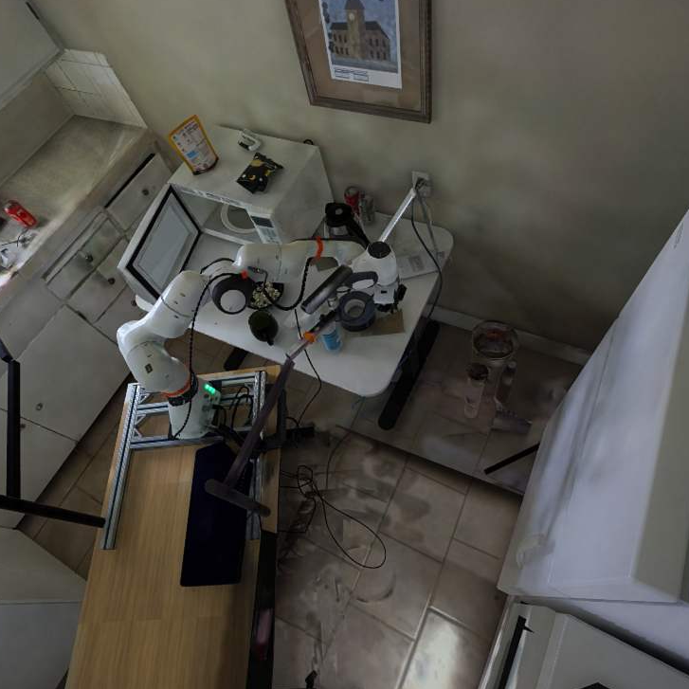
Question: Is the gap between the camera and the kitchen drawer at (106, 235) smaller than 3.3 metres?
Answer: Yes.

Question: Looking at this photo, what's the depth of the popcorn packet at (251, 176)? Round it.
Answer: 1.7 metres or so.

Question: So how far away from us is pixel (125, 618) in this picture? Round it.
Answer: 1.4 metres, roughly.

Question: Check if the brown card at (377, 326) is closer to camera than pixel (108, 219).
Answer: Yes.

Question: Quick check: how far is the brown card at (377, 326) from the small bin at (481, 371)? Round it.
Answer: About 0.5 metres, straight-line.

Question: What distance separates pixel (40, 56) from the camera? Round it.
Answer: Estimated at 1.9 metres.

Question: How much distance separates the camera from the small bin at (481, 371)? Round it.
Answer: The small bin at (481, 371) sits about 1.9 metres away.

